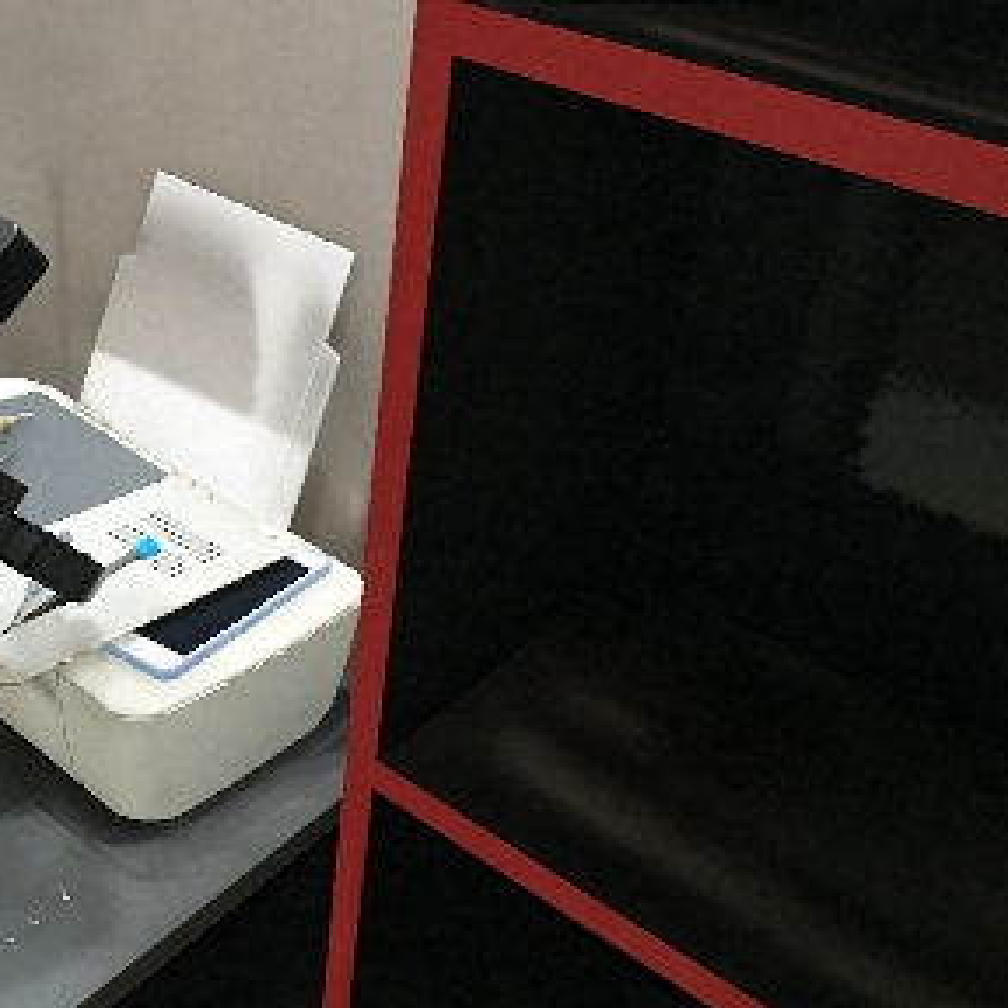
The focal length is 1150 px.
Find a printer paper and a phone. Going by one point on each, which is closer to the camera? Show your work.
Printer paper: at (183, 397), depth ≈ 90.0 cm
Phone: at (197, 624), depth ≈ 74.2 cm
Comparison: 74.2 < 90.0
Closer to the camera: phone
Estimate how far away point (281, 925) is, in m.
0.828
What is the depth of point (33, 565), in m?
0.625
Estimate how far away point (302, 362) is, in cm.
84.1
